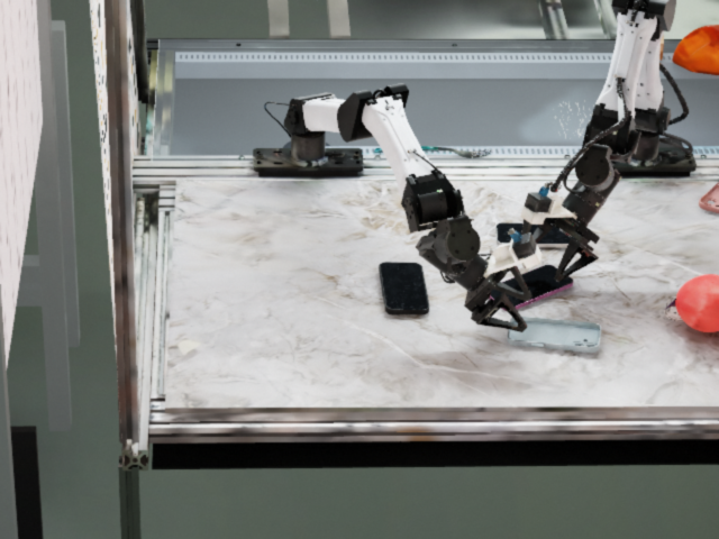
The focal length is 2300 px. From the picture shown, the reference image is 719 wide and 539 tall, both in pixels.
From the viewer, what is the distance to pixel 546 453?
361.0cm

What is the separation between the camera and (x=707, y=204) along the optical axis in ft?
13.443

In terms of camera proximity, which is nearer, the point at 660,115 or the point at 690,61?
the point at 660,115

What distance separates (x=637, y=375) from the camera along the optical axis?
366.8cm

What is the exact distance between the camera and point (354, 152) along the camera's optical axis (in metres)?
4.212

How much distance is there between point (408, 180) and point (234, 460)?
1.742 ft

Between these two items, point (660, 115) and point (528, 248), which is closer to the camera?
point (528, 248)

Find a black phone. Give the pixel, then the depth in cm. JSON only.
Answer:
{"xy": [397, 280], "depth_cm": 386.5}

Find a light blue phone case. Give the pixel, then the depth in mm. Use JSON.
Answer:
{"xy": [551, 336], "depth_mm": 3750}

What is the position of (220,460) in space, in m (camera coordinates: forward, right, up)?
(3.571, -0.216, -0.298)

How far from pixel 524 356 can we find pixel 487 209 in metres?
0.460

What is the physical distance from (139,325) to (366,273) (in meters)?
0.394

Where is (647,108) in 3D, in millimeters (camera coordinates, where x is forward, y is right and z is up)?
(4097, 514, 287)

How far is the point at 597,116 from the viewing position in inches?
151.09

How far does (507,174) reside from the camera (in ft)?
13.781

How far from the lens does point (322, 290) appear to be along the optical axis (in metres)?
3.855

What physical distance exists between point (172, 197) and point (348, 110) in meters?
0.452

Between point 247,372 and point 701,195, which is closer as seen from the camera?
point 247,372

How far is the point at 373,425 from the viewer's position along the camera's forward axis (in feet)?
11.676
